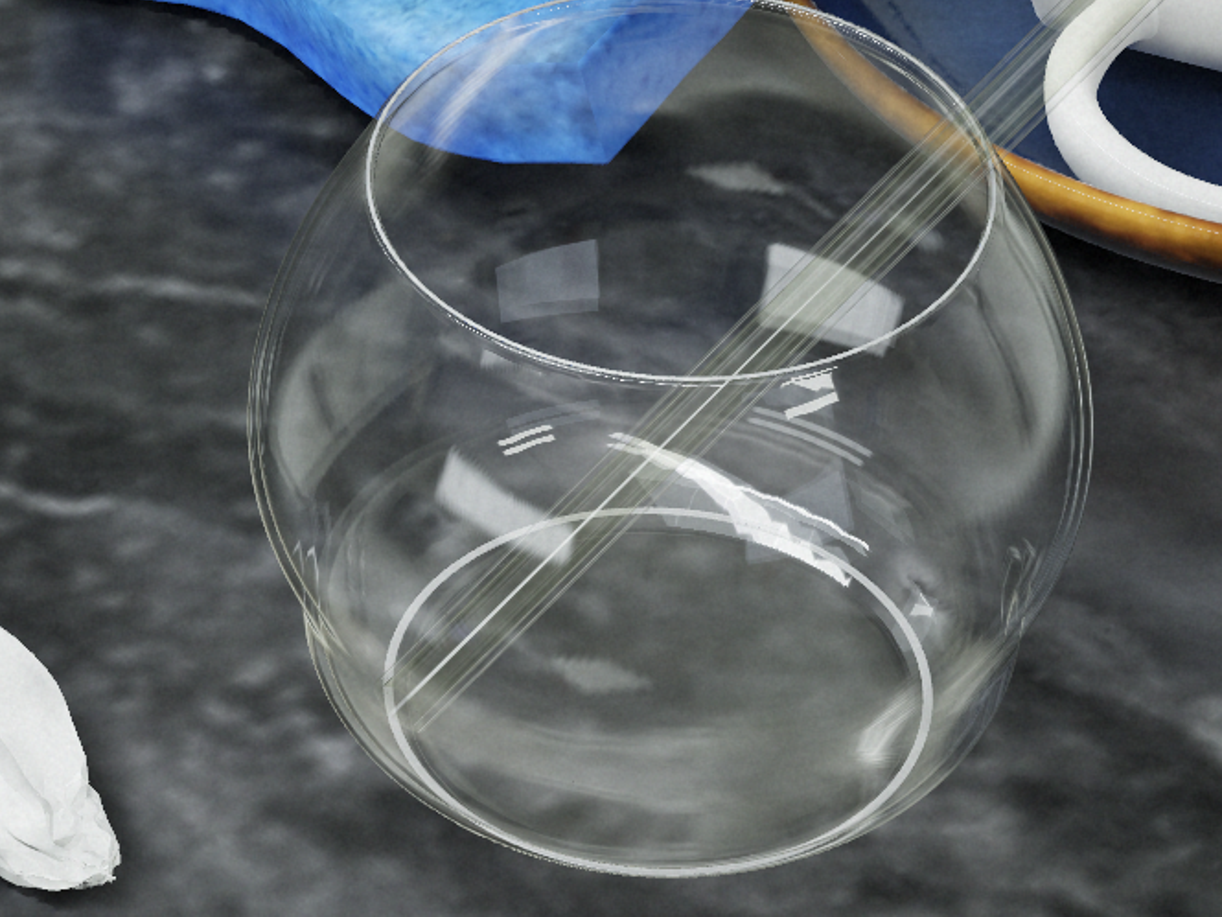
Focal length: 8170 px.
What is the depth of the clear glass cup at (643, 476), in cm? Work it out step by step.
Actual size: about 13.2 cm
Endpoints: (477, 834), (855, 24)
Size in pixels = sqrt((855 - 477)^2 + (834 - 24)^2) = 894 px
Depth = focal length * actual size / size in pixels = 8170 * 13.2 / 894 = 120.6 cm
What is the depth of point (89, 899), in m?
1.191
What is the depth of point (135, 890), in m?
1.193
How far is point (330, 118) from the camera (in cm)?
133.6
